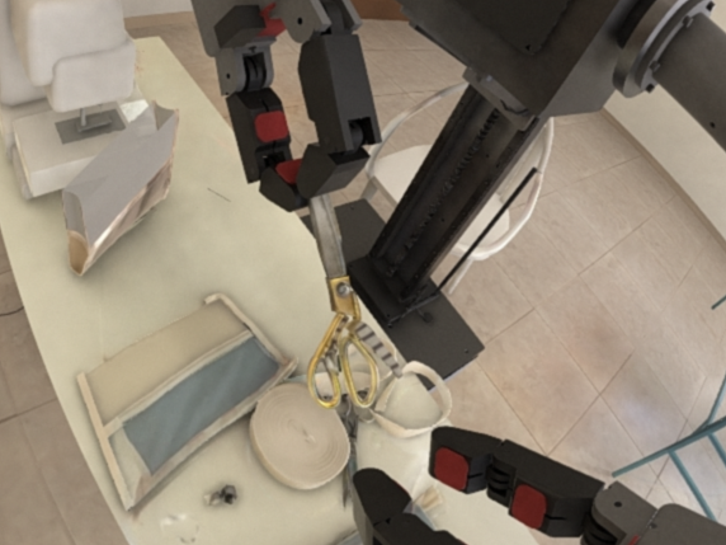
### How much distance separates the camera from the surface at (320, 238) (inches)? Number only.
17.0

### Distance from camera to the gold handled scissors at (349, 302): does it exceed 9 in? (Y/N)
Y

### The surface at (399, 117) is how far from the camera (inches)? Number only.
54.5

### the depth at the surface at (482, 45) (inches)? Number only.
19.0

